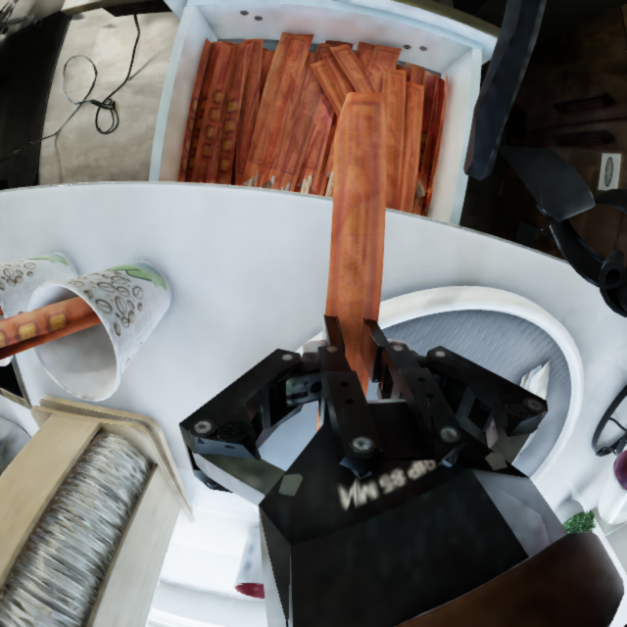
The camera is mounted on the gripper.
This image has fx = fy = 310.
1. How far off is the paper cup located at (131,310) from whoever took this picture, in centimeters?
It's 18.9 cm away.
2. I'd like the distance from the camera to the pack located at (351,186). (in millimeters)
141 mm, roughly.
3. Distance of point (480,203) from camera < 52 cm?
no
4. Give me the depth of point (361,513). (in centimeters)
I'd say 6.0 cm.
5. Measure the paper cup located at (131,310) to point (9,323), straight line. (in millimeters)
That's roughly 95 mm.
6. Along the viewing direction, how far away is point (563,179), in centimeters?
Roughly 4.4 cm from the viewpoint.
